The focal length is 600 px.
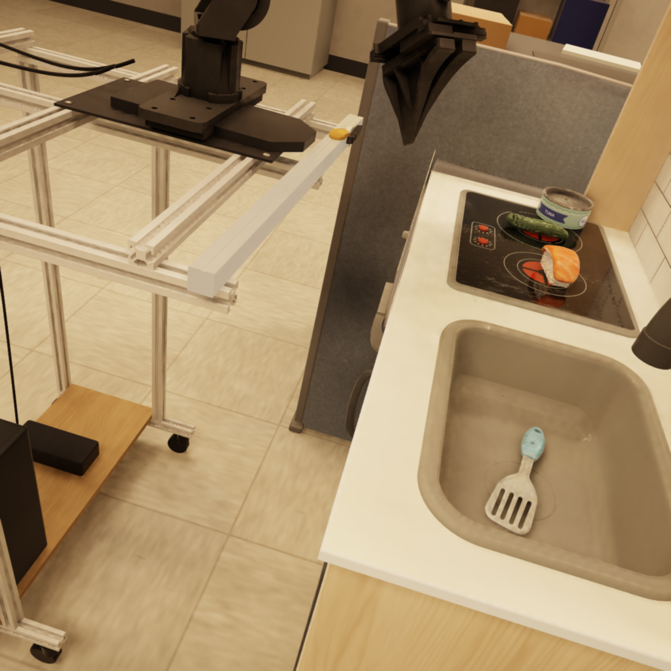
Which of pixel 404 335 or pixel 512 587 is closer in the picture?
pixel 512 587

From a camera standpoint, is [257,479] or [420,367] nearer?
[420,367]

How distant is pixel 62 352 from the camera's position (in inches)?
45.19

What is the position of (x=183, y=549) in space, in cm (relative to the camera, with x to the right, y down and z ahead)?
(-27.1, 38.1, 106.1)

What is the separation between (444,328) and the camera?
1.724 ft

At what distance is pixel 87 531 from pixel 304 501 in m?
0.402

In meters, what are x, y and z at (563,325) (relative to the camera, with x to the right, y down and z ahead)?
(0.220, -0.009, 0.574)

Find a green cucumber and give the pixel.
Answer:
(535, 227)

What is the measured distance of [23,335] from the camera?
143.4 centimetres

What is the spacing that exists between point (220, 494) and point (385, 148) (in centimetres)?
71.9

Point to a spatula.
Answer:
(534, 443)

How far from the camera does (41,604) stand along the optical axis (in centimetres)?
94.1

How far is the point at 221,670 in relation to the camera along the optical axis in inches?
35.86

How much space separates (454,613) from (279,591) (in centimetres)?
75.4

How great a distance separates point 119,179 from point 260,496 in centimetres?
152.0

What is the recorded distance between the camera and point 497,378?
566 mm

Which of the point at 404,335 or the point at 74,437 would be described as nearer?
the point at 404,335

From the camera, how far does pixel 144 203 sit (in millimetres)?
2097

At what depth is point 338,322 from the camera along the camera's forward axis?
3.922ft
